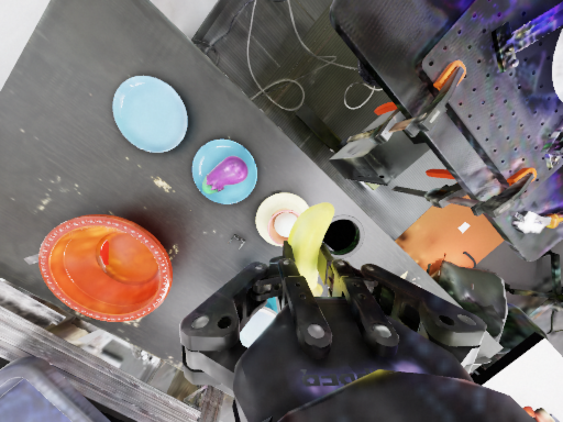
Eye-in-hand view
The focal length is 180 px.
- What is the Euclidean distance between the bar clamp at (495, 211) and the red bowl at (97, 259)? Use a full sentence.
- The Euclidean distance from the bar clamp at (495, 211) to the red bowl at (97, 259) measures 65.5 centimeters.
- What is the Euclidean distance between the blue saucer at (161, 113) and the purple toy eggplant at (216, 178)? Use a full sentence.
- The Euclidean distance from the blue saucer at (161, 113) to the purple toy eggplant at (216, 178) measures 12.4 centimeters.
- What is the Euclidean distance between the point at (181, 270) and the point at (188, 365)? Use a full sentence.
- The Euclidean distance from the point at (181, 270) to the point at (188, 365) measures 29.6 centimeters.
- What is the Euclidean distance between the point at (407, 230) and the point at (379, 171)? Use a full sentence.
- The Euclidean distance from the point at (407, 230) to the point at (379, 171) measures 89.0 centimeters.
